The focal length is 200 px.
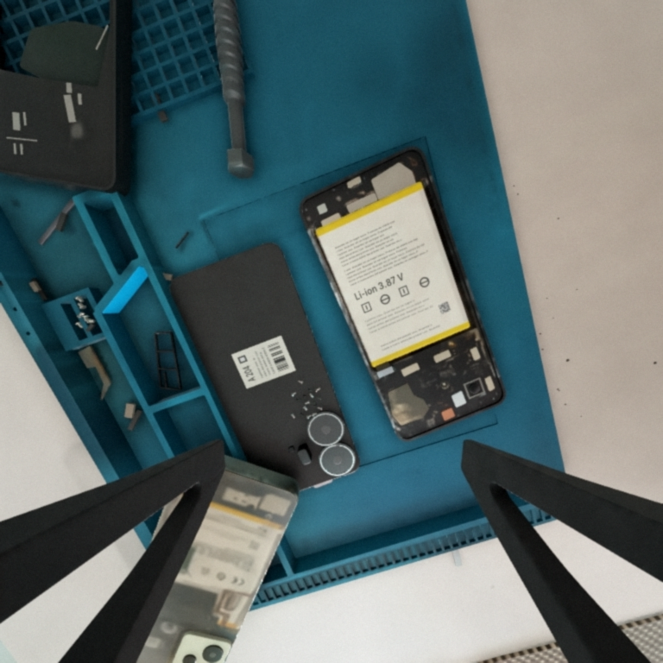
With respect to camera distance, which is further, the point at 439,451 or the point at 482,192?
the point at 439,451

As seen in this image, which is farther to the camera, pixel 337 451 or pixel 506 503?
pixel 337 451

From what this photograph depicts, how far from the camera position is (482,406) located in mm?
128

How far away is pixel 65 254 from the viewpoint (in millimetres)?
119

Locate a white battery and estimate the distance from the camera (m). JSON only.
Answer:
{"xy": [396, 246], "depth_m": 0.113}

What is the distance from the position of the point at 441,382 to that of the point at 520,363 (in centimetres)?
5.6

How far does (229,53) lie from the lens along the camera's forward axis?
0.321 feet

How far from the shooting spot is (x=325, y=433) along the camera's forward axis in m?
0.131

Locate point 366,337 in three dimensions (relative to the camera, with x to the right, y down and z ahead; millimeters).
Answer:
(21, 3, 120)

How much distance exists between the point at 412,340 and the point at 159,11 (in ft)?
0.732

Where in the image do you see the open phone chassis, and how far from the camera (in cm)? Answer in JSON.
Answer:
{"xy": [434, 394], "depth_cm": 12.7}

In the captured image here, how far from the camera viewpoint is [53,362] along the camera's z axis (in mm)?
114

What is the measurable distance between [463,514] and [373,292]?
173 millimetres

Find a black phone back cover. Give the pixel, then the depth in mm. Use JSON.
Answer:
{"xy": [264, 337], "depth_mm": 123}

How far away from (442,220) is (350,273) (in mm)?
60

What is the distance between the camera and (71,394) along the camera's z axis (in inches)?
4.61

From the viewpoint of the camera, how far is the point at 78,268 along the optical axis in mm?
120

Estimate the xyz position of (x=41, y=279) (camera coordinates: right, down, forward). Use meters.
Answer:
(-0.179, -0.032, 0.121)

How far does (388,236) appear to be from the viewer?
11.2 cm
